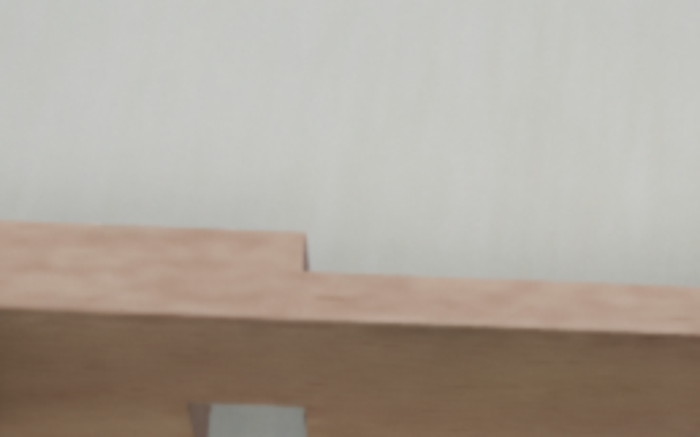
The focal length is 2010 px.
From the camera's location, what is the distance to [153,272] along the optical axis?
116 millimetres

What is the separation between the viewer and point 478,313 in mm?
114

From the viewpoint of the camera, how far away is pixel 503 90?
0.16m

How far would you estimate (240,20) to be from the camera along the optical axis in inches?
6.38

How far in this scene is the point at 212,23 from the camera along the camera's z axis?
16.2 centimetres

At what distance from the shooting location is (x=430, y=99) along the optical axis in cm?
15.8

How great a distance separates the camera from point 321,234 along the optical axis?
0.15 m

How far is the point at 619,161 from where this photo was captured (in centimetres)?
15.5
